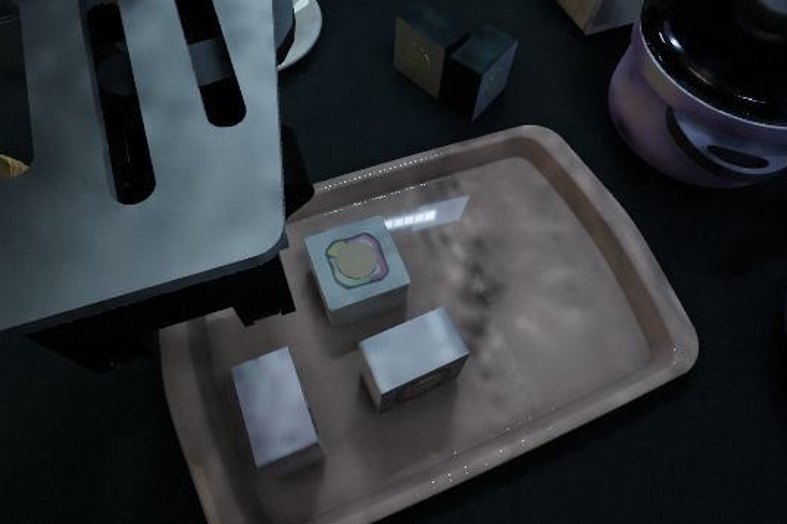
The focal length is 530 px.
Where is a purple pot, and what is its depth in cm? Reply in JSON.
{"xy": [643, 99], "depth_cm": 27.5}
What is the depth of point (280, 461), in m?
0.178
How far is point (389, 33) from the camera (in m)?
0.339
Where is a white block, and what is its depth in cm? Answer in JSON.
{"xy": [417, 351], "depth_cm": 19.6}
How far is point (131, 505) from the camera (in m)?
0.199
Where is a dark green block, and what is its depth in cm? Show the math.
Position in the image: (412, 53)
Edge pixels: (406, 76), (447, 16)
Size in the image = √((447 − 406)² + (76 − 16)²) = 73 px
Actual size ≈ 4.2 cm
Distance from the camera = focal length × actual size ÷ size in the image = 530 × 4.2 ÷ 73 = 30.5 cm
